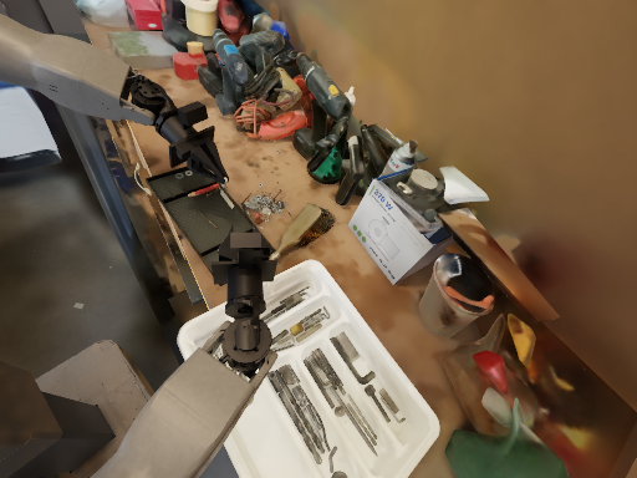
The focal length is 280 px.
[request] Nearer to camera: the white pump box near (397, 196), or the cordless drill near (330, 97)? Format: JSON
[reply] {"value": "white pump box"}
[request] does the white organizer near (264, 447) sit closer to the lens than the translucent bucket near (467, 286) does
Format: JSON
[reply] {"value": true}
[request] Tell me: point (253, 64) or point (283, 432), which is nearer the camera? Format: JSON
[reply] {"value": "point (283, 432)"}
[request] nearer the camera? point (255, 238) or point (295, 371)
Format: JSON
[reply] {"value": "point (255, 238)"}
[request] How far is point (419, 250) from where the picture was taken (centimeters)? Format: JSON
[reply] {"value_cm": 61.7}
